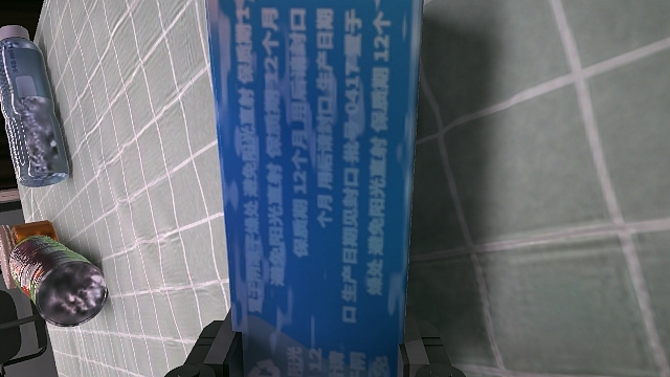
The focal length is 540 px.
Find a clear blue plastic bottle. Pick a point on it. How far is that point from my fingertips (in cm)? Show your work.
Where the fingertips would meet: pixel (320, 339), depth ≈ 16.9 cm
Clear blue plastic bottle: pixel (26, 87), depth ≈ 57.1 cm
Forward = object depth − fingertip depth = 57.1 − 16.9 = 40.2 cm
Right of the fingertips ≈ -32.3 cm
Down from the fingertips ≈ -15.5 cm
Distance = √(forward² + right² + down²) = √(40.2² + (-32.3)² + (-15.5)²) = 53.8 cm
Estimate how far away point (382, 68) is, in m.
0.13
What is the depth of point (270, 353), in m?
0.15
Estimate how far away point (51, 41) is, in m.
0.57
